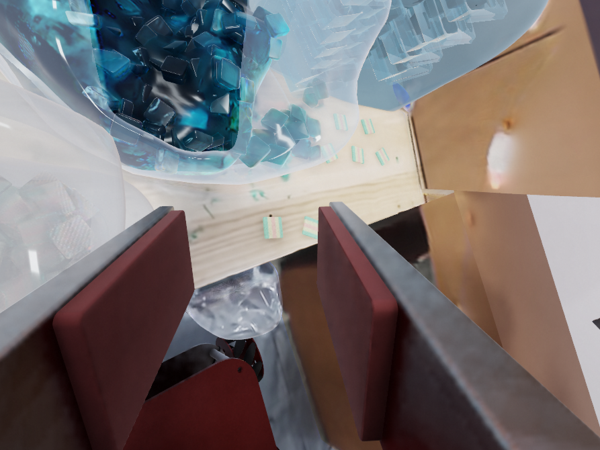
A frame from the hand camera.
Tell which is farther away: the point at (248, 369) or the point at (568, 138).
the point at (248, 369)
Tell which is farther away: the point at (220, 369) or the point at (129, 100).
the point at (220, 369)
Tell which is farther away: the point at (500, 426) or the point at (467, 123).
the point at (467, 123)
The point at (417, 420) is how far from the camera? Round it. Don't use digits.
three centimetres
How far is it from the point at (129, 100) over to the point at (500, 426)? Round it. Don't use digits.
twenty-three centimetres
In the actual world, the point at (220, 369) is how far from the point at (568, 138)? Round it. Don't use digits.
seventy-one centimetres
